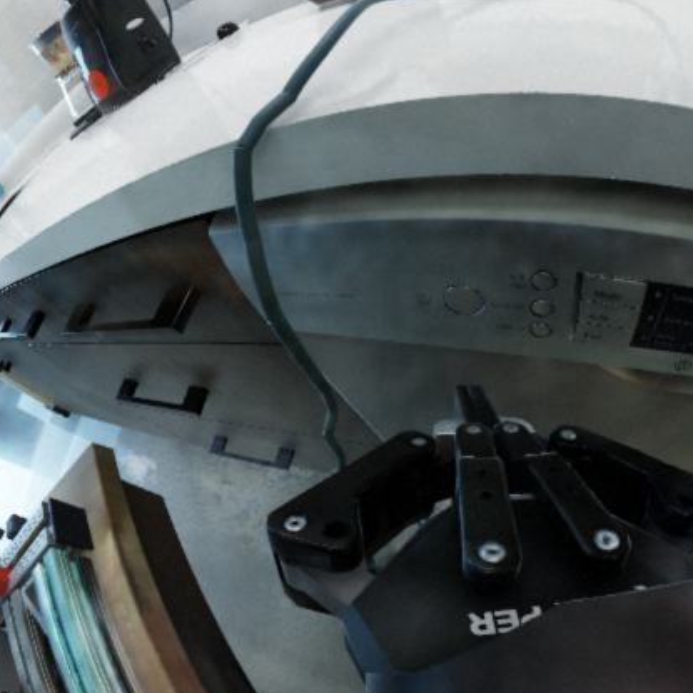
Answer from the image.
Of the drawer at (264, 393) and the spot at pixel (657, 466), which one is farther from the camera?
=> The drawer at (264, 393)
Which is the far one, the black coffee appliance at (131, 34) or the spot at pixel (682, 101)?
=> The black coffee appliance at (131, 34)
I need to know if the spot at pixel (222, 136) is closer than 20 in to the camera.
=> Yes
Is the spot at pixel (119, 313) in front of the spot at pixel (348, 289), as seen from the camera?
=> No
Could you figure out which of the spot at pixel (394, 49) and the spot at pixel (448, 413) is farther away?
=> The spot at pixel (448, 413)
